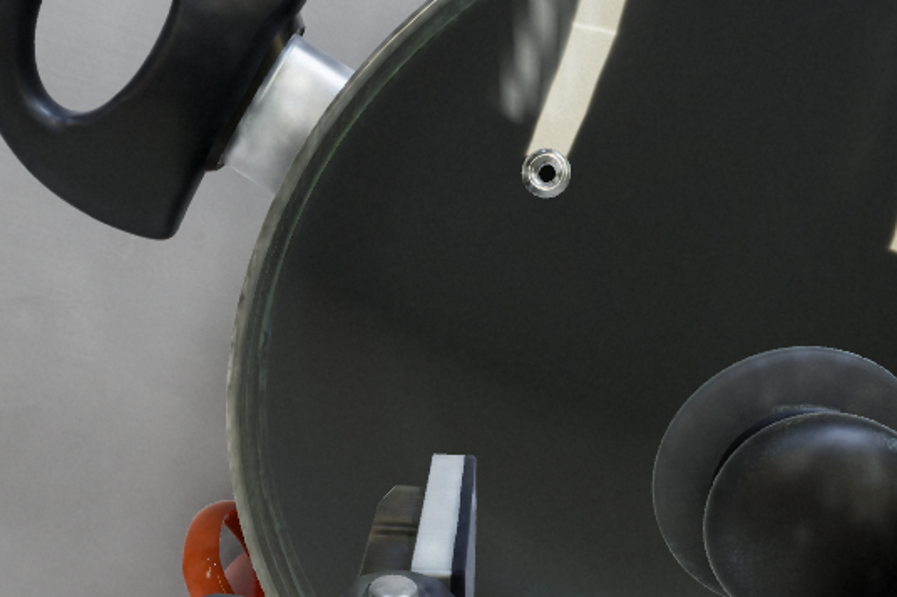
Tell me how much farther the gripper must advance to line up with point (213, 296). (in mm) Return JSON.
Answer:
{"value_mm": 174}
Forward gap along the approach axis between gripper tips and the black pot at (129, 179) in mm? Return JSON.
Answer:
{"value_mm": 68}
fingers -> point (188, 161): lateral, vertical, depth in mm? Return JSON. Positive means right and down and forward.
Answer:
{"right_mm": -99, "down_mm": -43, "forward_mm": 70}
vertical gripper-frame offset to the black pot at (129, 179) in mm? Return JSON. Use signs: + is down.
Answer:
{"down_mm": -40}
